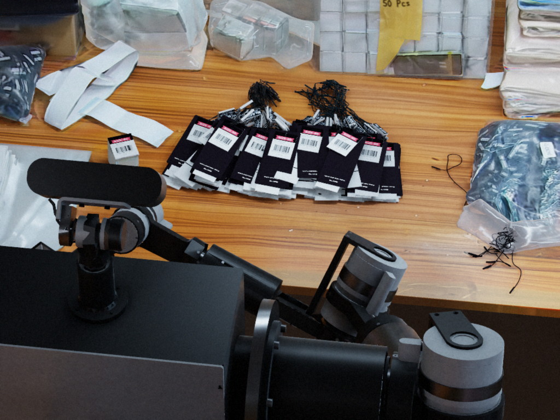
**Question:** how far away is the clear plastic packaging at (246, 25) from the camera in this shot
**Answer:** 3.69 m

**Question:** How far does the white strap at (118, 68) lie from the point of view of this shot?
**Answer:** 3.70 m

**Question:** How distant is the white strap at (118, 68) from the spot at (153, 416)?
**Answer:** 1.15 m

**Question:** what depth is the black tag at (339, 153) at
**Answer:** 3.49 m

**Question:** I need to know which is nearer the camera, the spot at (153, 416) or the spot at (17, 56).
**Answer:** the spot at (153, 416)

